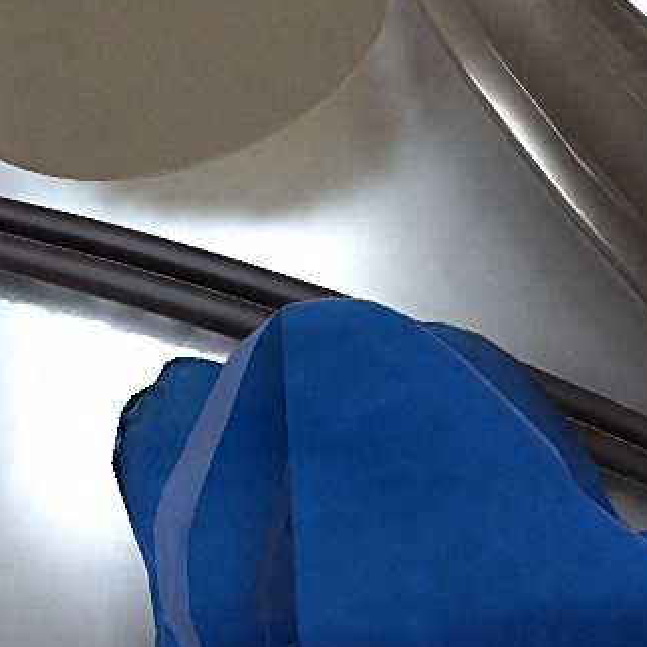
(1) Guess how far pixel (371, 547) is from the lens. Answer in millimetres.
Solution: 58 millimetres
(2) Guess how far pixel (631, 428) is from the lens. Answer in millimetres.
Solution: 116 millimetres
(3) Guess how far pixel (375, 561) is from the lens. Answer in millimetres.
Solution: 58 millimetres
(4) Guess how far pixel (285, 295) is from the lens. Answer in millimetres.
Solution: 124 millimetres
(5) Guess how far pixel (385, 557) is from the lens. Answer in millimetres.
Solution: 58 millimetres
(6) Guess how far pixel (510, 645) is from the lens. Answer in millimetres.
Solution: 56 millimetres
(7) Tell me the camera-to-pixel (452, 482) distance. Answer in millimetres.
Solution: 59 millimetres
